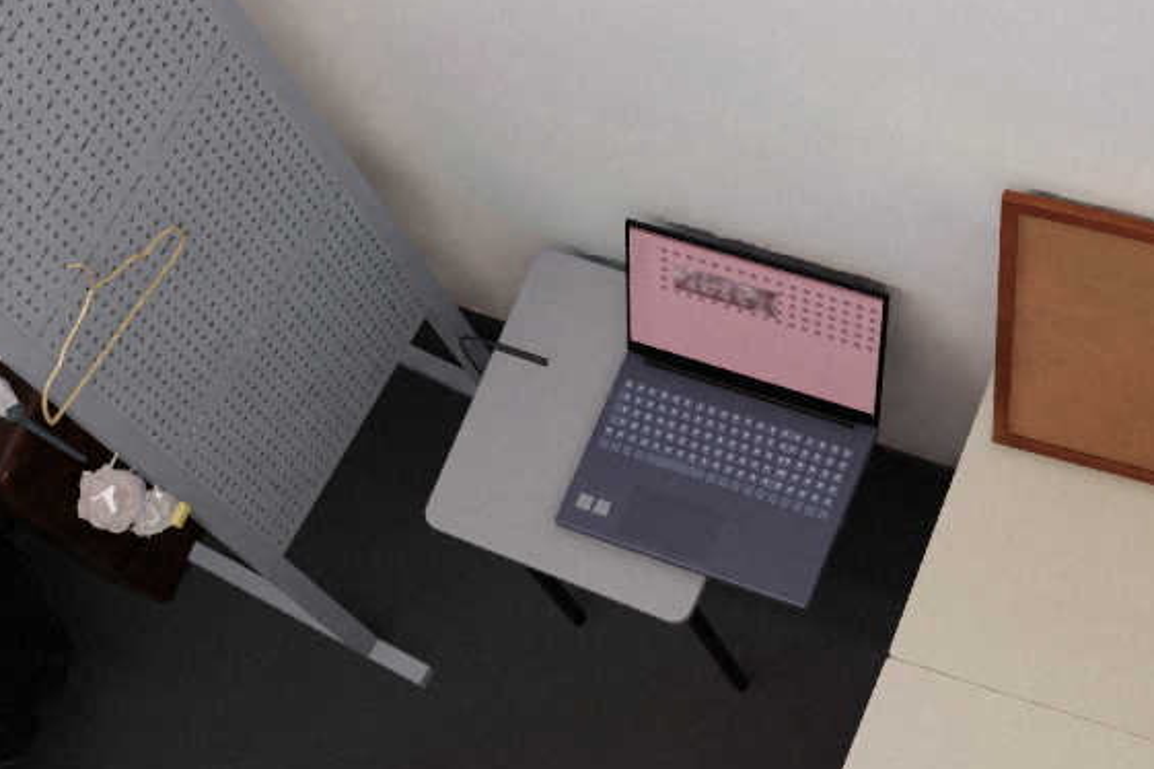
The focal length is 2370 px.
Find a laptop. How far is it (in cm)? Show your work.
Location: (731, 488)
Edge pixels: (682, 569), (771, 259)
Size in pixels = sqrt((771 - 682)^2 + (569 - 259)^2) = 323 px
Actual size: about 41.8 cm
Distance from the camera = focal length * actual size / size in pixels = 2370 * 41.8 / 323 = 306.7 cm
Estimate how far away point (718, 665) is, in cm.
348.6
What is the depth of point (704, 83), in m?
2.642
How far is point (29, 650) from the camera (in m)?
3.590
